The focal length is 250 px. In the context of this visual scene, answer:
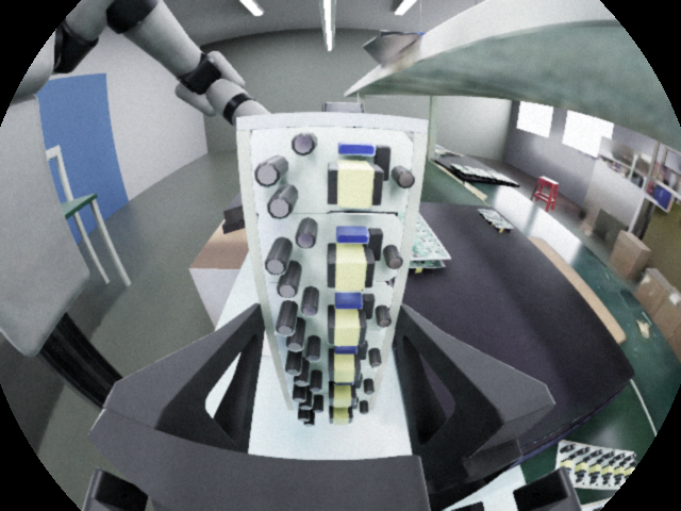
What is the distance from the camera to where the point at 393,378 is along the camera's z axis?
0.914 feet

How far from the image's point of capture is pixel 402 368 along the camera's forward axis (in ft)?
0.329

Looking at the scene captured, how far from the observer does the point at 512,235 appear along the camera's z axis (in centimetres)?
46.6

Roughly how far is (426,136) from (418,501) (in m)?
0.095

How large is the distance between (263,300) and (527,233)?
0.781 meters

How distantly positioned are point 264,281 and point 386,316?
5.3 cm

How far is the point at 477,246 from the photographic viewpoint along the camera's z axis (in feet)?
1.395

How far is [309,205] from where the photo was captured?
0.085 m

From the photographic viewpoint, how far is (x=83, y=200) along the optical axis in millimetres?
948

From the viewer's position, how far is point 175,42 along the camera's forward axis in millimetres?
232

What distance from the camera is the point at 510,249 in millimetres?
419

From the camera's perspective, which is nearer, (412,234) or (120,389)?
(120,389)

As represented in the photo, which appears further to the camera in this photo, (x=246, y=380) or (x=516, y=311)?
(x=516, y=311)

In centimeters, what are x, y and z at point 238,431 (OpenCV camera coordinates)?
(-3.9, 6.8, 7.4)

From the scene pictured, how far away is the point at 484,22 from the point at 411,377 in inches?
11.96

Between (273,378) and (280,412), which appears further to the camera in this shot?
(273,378)

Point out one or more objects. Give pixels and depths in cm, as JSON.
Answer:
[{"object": "circuit board panel", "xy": [333, 273], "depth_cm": 8.3}, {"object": "green circuit board", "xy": [436, 251], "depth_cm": 34.9}]

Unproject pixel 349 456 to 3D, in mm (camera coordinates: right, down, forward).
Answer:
(9, 205, 199)
